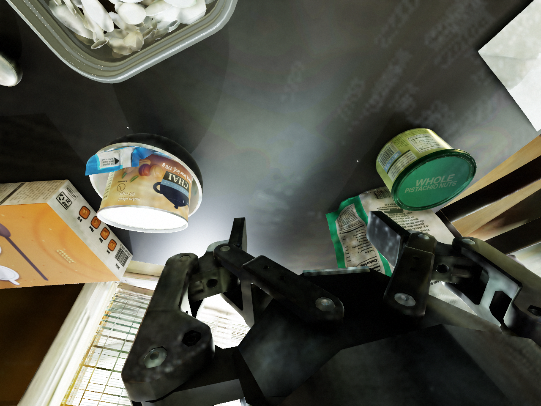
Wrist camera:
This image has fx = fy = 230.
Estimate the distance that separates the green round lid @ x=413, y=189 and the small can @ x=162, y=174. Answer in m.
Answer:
Measured in 3D, the distance from the green round lid @ x=413, y=189 to the small can @ x=162, y=174 is 0.285 meters.
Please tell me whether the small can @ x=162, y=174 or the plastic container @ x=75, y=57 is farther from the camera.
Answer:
As for the small can @ x=162, y=174 and the plastic container @ x=75, y=57, the farther away is the small can.
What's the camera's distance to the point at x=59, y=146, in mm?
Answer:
The depth of the point at x=59, y=146 is 284 millimeters.
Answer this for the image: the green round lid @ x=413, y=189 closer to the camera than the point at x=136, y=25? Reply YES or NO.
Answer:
NO
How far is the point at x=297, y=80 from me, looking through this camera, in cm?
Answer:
The point at x=297, y=80 has a depth from the camera of 24.5 centimeters.
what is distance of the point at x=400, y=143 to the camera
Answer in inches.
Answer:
The point at x=400, y=143 sits 11.2 inches from the camera.
